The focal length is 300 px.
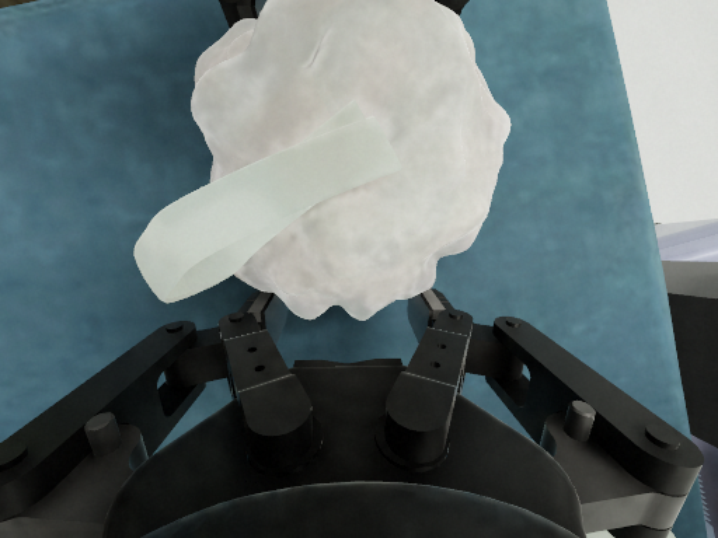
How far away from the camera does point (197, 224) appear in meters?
0.074

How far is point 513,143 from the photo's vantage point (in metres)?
0.212

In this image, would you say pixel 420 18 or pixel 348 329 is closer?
pixel 420 18

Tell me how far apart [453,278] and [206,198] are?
0.578ft

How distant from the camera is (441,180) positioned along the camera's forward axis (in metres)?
0.093

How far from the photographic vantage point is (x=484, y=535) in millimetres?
24

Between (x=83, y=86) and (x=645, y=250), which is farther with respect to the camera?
(x=645, y=250)

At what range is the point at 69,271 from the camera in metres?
0.204

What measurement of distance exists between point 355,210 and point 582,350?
0.715 feet

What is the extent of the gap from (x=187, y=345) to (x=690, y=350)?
0.405m

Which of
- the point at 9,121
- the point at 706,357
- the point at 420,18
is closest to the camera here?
the point at 420,18

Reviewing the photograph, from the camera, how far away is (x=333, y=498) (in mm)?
26

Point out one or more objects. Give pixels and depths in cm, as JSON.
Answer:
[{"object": "loofah", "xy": [307, 198], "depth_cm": 7.6}]

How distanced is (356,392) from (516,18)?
26.5cm

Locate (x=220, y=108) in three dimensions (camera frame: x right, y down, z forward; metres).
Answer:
(-0.039, -0.045, 0.085)

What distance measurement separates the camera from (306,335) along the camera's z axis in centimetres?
21.2

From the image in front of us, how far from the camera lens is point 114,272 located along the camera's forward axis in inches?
8.07

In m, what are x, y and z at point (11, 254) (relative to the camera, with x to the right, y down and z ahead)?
(-0.231, -0.010, 0.202)
